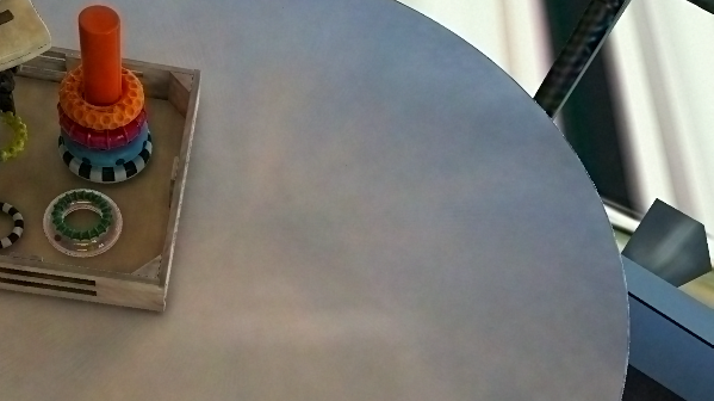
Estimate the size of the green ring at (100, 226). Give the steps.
Real size ≈ 6.0 cm
Edges: (53, 218), (110, 211)
Size in the image = √((110 - 53)² + (218 - 211)²) = 57 px
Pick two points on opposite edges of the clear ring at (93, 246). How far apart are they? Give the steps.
Real size ≈ 8.3 cm
Edges: (43, 222), (122, 222)
Size in the image = 122 - 43 = 79 px
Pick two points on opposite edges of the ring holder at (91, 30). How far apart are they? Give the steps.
Real size ≈ 3.9 cm
Edges: (81, 56), (121, 55)
Size in the image = √((121 - 81)² + (56 - 55)²) = 40 px
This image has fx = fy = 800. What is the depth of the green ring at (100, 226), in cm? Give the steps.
Depth = focal length × real size / size in the image = 800 × 6.0 / 57 = 84.2 cm
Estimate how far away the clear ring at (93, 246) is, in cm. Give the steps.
Depth = focal length × real size / size in the image = 800 × 8.3 / 79 = 84.1 cm
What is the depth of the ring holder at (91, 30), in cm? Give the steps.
Depth = focal length × real size / size in the image = 800 × 3.9 / 40 = 78.0 cm
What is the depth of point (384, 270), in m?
0.91
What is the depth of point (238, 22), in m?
1.07
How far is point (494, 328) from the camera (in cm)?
89.1
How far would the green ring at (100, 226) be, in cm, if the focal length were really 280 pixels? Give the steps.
Depth = focal length × real size / size in the image = 280 × 6.0 / 57 = 29.5 cm
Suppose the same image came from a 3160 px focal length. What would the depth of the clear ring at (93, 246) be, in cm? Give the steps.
Depth = focal length × real size / size in the image = 3160 × 8.3 / 79 = 332.0 cm
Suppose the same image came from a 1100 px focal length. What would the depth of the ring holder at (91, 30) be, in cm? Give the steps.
Depth = focal length × real size / size in the image = 1100 × 3.9 / 40 = 107.2 cm
